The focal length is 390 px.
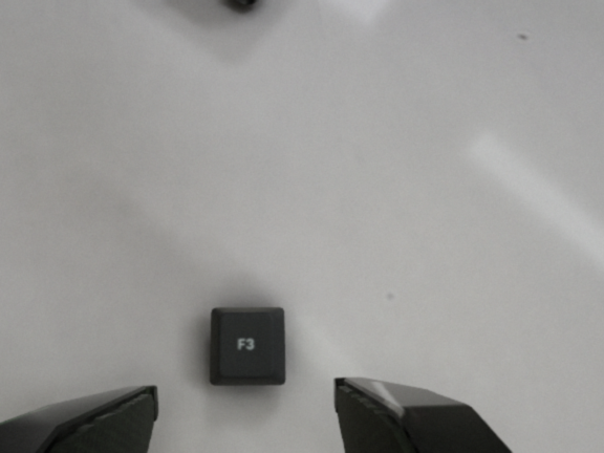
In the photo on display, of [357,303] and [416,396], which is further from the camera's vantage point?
[357,303]

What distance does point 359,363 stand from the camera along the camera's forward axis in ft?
0.34

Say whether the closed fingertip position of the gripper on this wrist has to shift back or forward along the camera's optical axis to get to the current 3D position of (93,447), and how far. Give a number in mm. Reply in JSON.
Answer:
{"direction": "back", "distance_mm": 27}

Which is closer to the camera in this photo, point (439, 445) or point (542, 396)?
point (439, 445)

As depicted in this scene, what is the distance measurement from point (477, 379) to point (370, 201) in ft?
0.17

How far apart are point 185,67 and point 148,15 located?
0.02 m

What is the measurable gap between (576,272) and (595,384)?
29mm

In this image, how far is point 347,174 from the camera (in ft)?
0.38

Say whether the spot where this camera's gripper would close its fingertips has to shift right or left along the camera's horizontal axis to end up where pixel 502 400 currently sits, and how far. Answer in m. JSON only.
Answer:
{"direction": "right", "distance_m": 0.059}

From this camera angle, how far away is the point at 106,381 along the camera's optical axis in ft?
0.32

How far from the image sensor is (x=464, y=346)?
107mm

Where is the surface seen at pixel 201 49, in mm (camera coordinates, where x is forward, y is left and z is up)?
(121, 31, 55)

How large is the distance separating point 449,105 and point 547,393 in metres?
0.08

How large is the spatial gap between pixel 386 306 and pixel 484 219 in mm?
38

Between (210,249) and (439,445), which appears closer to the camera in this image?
(439,445)

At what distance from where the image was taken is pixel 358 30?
4.99 inches

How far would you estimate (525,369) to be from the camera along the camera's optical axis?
0.353 feet

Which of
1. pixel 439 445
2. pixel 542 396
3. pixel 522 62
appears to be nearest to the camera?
pixel 439 445

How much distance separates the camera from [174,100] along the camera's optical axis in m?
0.12

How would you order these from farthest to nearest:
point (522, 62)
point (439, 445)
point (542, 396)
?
1. point (522, 62)
2. point (542, 396)
3. point (439, 445)

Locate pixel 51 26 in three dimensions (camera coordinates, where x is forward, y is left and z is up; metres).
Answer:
(0.119, 0.080, 0.064)

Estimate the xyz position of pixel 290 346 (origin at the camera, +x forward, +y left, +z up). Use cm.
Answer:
(10.3, 0.3, -3.1)

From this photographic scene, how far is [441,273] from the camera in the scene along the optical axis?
111 mm

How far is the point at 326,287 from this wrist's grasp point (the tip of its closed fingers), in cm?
4.5

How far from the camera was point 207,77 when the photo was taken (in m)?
0.12

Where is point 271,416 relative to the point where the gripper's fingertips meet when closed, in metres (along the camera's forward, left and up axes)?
(0.032, -0.001, -0.018)
